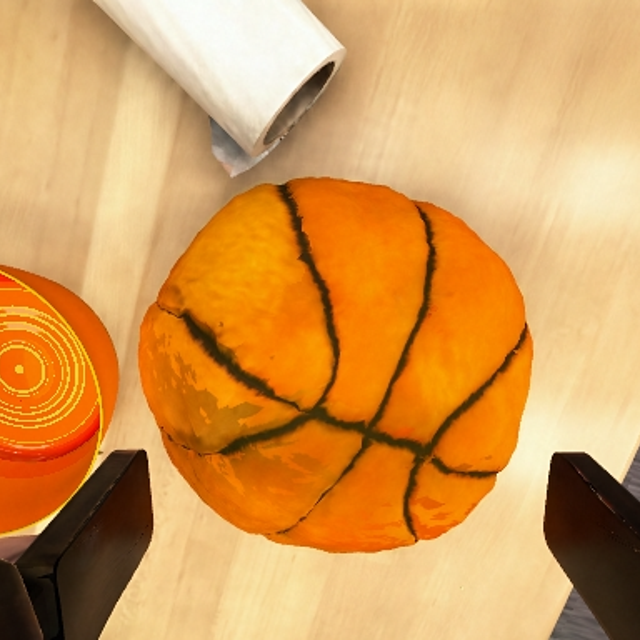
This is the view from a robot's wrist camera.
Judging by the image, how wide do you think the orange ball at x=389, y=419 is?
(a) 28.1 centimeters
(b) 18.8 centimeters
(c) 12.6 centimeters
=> c
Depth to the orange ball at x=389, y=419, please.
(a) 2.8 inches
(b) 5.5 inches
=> b
